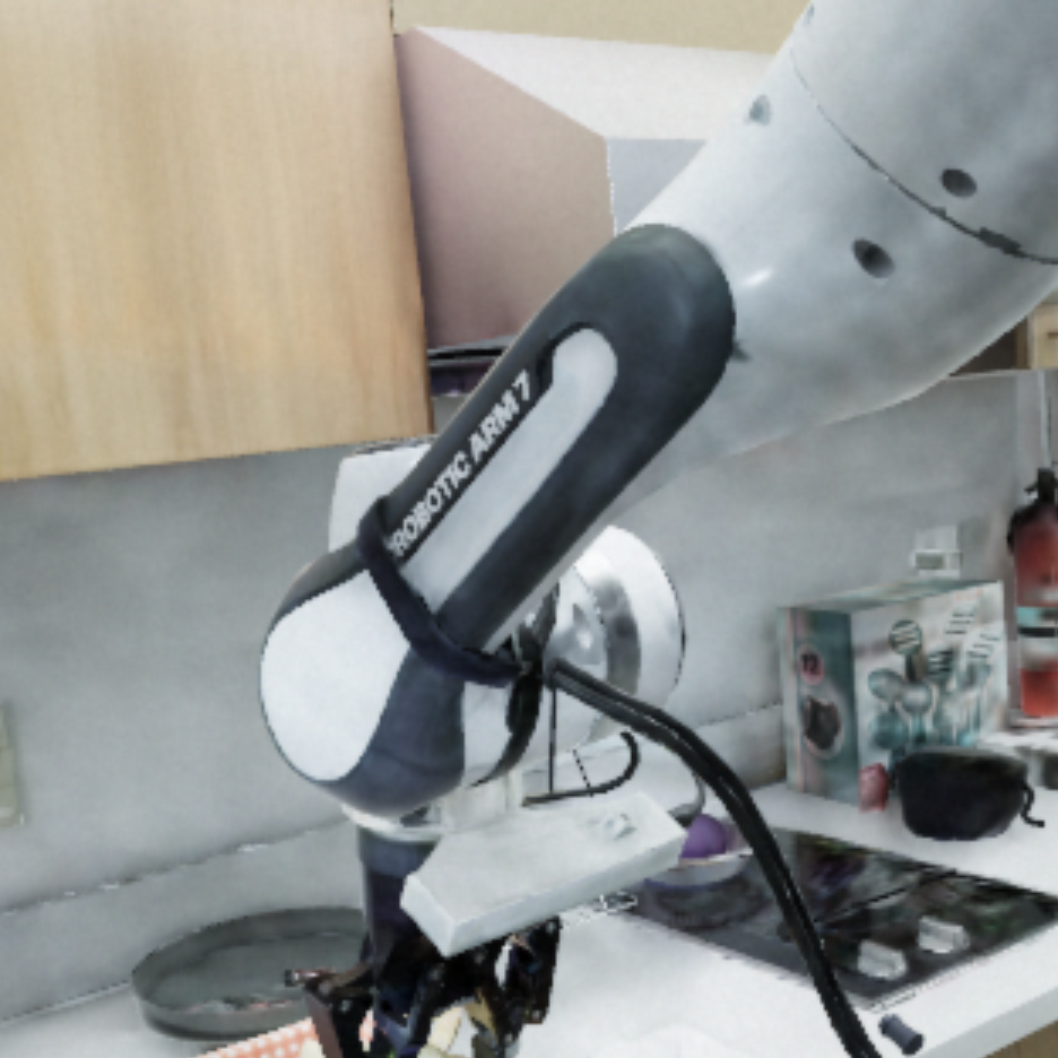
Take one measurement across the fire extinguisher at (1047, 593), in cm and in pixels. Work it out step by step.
Physical size ≈ 35.9 cm
Edges: (1040, 468), (1054, 718)
Size in pixels = √((1054 - 1040)² + (718 - 468)²) = 250 px
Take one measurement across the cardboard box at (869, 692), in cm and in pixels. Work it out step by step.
Physical size ≈ 28.4 cm
Edges: (783, 698), (1007, 683)
Size in pixels = √((1007 - 783)² + (698 - 683)²) = 225 px
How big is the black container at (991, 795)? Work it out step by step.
Physical size ≈ 14.9 cm
Edges: (895, 793), (1034, 793)
Size in pixels = 1034 - 895 = 139 px
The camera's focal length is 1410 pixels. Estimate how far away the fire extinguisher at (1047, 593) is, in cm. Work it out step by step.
Depth = focal length · physical size / size in pixels = 1410 · 35.9 / 250 = 202.5 cm
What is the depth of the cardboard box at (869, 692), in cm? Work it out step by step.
Depth = focal length · physical size / size in pixels = 1410 · 28.4 / 225 = 178.0 cm
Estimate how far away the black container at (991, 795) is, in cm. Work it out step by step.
Depth = focal length · physical size / size in pixels = 1410 · 14.9 / 139 = 151.1 cm
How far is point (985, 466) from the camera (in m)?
2.066
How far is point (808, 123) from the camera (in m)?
0.396
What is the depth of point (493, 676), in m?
0.485
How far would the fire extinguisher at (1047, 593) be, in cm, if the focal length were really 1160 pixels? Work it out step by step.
Depth = focal length · physical size / size in pixels = 1160 · 35.9 / 250 = 166.6 cm
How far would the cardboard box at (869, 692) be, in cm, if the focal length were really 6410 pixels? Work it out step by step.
Depth = focal length · physical size / size in pixels = 6410 · 28.4 / 225 = 809.1 cm
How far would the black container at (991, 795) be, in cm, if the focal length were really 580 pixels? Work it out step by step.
Depth = focal length · physical size / size in pixels = 580 · 14.9 / 139 = 62.2 cm
